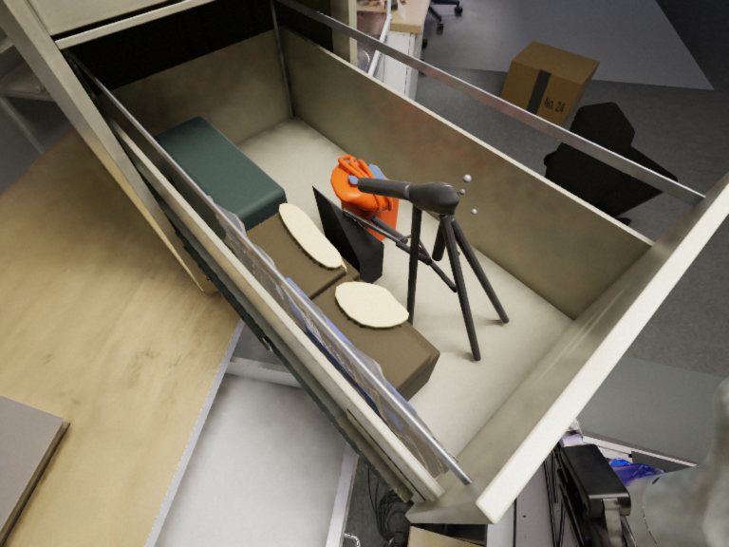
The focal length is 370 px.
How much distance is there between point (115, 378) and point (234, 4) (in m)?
0.750

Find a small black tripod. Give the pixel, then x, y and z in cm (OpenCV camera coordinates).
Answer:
[443,194], at (6.7, -6.7, 31.8)

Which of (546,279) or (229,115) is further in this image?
(229,115)

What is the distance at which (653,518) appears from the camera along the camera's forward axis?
440 millimetres

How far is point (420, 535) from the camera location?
1.129 metres

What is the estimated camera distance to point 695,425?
68.4 centimetres

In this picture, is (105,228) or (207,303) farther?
(105,228)

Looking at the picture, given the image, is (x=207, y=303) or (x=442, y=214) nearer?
(x=442, y=214)

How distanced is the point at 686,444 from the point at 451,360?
531 mm

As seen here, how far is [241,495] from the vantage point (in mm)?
638

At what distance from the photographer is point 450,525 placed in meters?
1.174

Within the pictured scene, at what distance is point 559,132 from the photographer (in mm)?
368

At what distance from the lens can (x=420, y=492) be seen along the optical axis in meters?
0.330

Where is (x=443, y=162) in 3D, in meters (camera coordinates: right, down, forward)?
(0.113, -0.157, 0.533)

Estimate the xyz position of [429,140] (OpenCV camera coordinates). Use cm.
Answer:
(9.2, -18.8, 52.8)

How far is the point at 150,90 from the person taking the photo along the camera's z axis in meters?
0.564

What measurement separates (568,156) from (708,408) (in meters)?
0.990

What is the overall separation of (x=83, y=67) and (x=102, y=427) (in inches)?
19.56
